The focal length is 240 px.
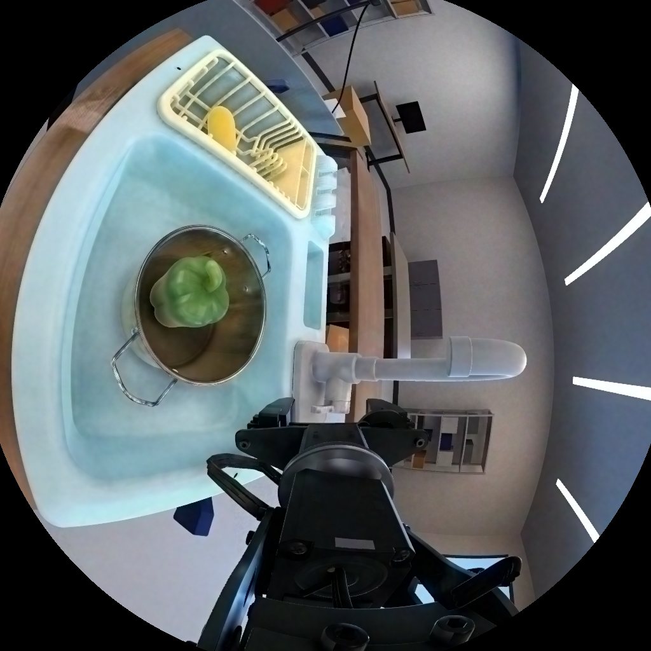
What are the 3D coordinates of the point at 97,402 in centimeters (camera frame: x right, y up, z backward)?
(-15.4, -5.2, -10.3)

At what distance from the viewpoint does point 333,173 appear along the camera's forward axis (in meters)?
0.263

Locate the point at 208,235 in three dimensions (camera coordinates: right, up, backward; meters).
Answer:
(-0.076, 0.058, -0.134)

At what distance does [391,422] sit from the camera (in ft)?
0.390

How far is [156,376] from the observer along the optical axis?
5.84 inches

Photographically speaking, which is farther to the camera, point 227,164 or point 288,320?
point 288,320

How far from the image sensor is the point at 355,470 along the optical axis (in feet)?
0.216

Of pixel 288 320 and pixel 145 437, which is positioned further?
pixel 288 320

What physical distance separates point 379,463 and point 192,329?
0.581ft

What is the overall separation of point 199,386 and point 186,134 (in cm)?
19.9

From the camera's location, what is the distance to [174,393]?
161mm

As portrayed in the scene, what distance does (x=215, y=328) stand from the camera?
0.645 feet

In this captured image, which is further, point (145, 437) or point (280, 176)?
point (280, 176)

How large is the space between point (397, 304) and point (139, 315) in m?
1.247

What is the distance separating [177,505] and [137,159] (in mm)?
225

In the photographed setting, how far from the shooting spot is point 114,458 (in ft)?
0.289

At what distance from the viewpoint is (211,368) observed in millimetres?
155
